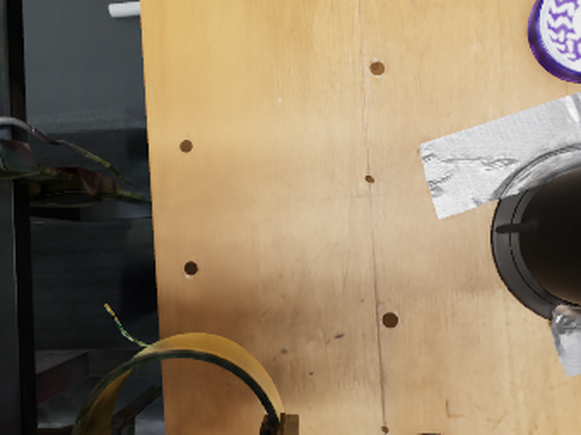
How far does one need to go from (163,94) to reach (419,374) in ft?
0.805

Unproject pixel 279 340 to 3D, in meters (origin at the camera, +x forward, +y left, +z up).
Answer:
(0.249, 0.007, -0.080)

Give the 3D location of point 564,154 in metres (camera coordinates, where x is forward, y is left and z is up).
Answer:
(0.241, -0.163, 0.037)

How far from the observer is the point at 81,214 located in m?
1.063

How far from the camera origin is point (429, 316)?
0.798 feet

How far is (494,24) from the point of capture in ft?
0.837

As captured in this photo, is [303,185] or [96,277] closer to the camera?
[303,185]

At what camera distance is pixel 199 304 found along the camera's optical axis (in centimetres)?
25.5

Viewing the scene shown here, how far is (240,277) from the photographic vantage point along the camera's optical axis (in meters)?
0.254

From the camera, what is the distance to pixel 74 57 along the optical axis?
1207 mm

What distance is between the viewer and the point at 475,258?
0.244 metres

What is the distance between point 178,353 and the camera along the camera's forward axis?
0.475 feet

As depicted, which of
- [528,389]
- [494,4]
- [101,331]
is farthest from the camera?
[101,331]

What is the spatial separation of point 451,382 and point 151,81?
0.902 ft

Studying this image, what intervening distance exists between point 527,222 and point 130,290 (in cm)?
111.4

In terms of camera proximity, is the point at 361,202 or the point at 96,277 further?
the point at 96,277

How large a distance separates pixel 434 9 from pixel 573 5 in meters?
0.077
